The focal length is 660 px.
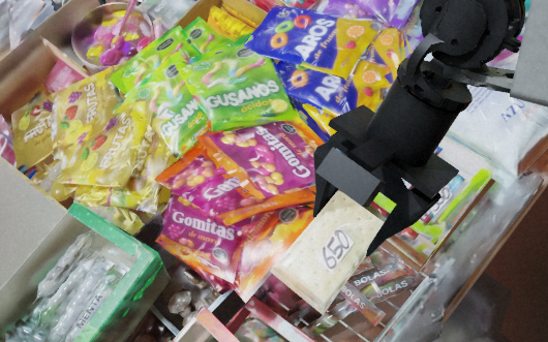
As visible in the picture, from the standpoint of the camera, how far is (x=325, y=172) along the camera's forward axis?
47.3cm

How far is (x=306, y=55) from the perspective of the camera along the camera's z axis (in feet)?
2.67

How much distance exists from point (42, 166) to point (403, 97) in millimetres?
487

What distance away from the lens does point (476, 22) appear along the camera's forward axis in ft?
1.49

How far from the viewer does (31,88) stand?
0.92 meters

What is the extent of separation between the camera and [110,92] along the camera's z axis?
2.691 ft

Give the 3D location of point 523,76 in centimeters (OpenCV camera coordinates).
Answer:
(16.9, -6.4, 44.9)

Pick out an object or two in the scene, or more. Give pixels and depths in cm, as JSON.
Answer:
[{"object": "blue gummy bag", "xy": [299, 28], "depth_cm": 84.9}, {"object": "green gummy bag", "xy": [199, 38], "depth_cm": 83.6}, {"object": "pale cracker pack", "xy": [343, 226], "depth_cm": 58.9}]

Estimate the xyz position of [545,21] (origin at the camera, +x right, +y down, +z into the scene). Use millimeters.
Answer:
(177, -98, 432)

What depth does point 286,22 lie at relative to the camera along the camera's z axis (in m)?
0.86

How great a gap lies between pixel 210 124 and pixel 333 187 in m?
0.21

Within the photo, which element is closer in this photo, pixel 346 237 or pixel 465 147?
pixel 346 237

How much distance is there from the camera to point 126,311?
0.68 m

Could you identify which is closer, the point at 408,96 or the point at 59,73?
the point at 408,96

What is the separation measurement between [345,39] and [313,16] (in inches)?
2.59

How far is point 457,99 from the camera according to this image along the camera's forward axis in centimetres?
49.9

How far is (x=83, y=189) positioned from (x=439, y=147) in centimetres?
43.3

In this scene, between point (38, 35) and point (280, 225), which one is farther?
point (38, 35)
